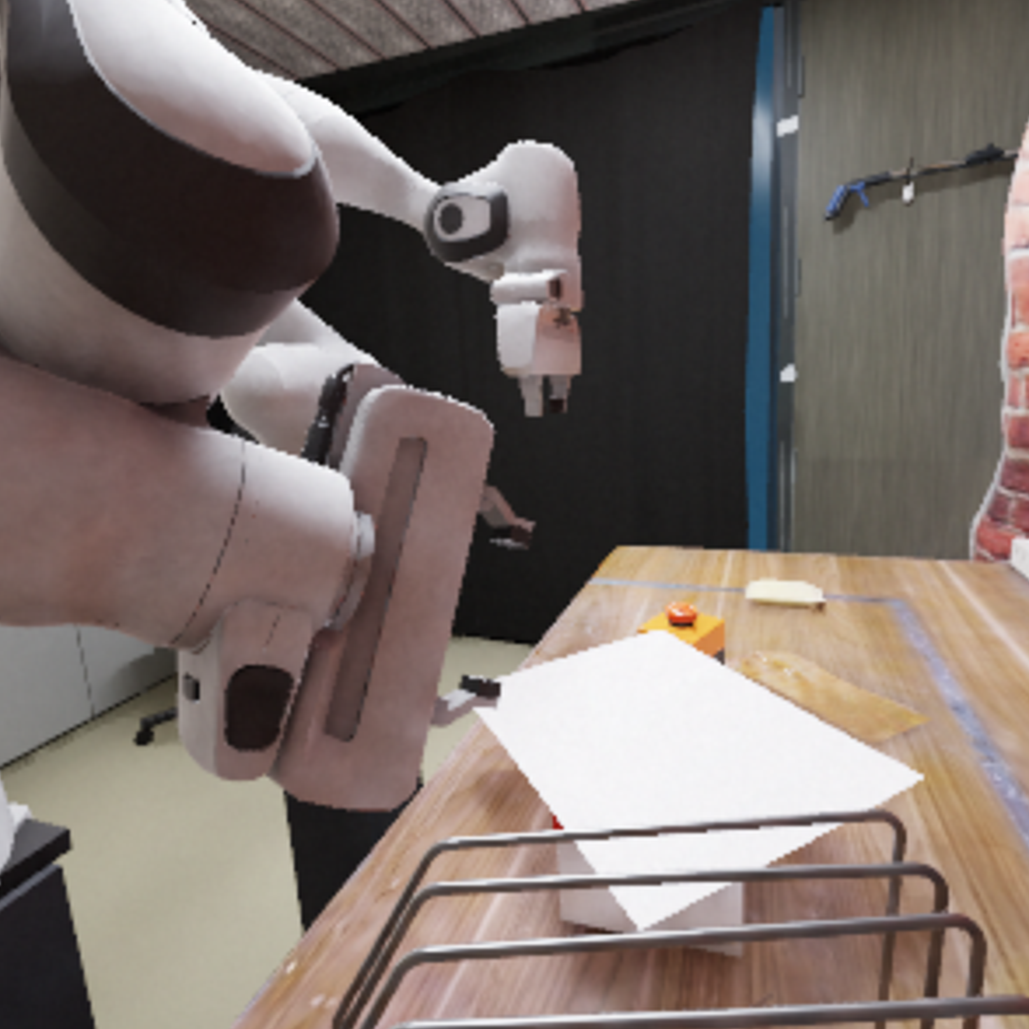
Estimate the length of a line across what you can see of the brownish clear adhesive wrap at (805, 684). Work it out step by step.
Real span ~ 19.4 cm
Edges: (740, 654), (905, 731)
Span in pixels = sqrt((905 - 740)**2 + (731 - 654)**2) = 182 px
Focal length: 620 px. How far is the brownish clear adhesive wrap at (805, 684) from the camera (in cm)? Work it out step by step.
Depth = focal length * real span / span in pixels = 620 * 19.4 / 182 = 66.1 cm
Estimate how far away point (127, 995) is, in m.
1.276
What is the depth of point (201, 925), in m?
1.434
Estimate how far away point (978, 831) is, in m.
0.460
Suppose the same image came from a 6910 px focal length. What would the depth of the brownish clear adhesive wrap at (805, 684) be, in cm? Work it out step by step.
Depth = focal length * real span / span in pixels = 6910 * 19.4 / 182 = 736.6 cm
